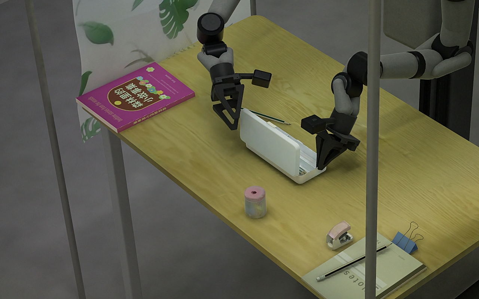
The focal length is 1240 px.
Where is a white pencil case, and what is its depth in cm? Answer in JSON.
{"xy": [258, 134], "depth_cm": 284.9}
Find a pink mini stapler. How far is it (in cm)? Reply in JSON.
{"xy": [341, 235], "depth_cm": 263.8}
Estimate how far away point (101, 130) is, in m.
3.16
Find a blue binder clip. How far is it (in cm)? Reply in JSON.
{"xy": [399, 239], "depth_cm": 263.6}
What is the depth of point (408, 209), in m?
2.73
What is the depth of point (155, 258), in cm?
374.7
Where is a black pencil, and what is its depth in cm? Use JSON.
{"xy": [351, 262], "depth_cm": 258.1}
